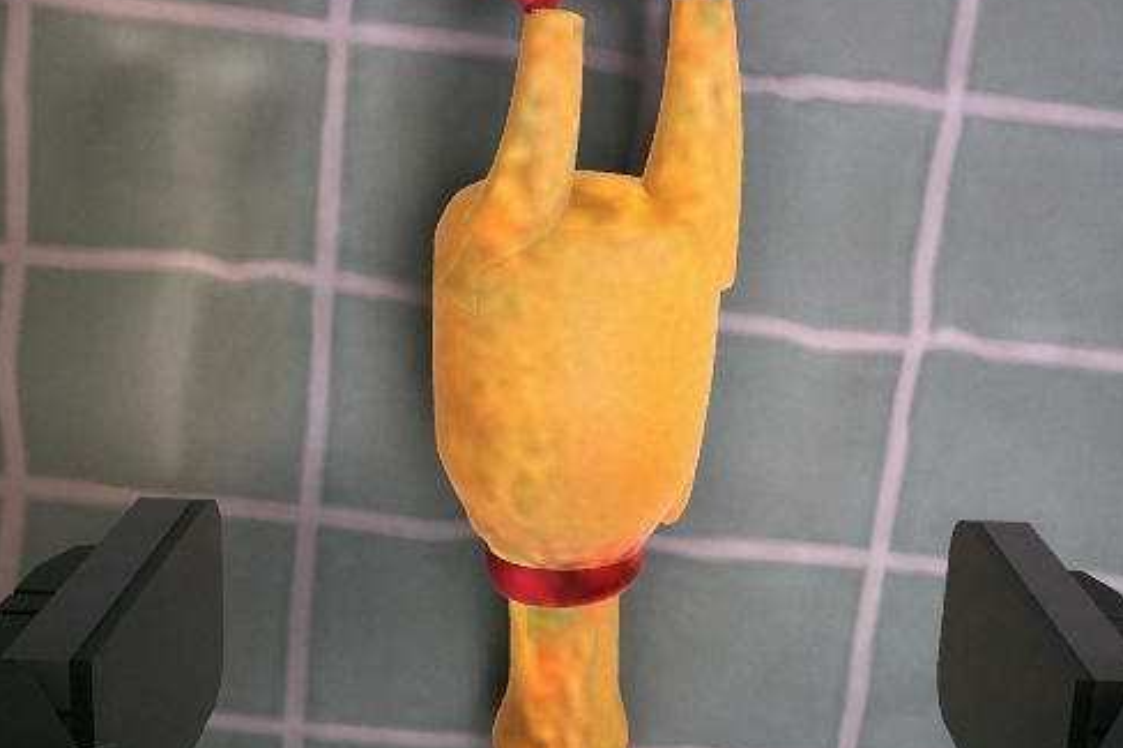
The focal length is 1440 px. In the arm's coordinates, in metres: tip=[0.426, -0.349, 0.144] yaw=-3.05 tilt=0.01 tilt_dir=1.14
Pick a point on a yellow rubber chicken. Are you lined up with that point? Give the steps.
Yellow rubber chicken: pixel (569, 482)
Going straight down, the gripper lands at: (590, 421)
Error right in the picture ≈ -0.003 m
Error up in the picture ≈ -0.009 m
Picture right, in the arm's axes = (cos(yaw), sin(yaw)) = (cos(-3.05), sin(-3.05)) = (-0.996, -0.091)
Picture up, in the arm's axes = (-sin(yaw), cos(yaw)) = (0.091, -0.996)
Move = error right × picture right + error up × picture up = -0.003 × (-0.996, -0.091) + (-0.009) × (0.091, -0.996) = (0.002, 0.009) m
Goal = tip + move = (0.426, -0.349) + (0.002, 0.009) = (0.428, -0.340) m
Distance to move = √(0.002² + 0.009²) = 0.009 m
Lined up (within 0.02 m)? 0.009 < 0.02, so yes
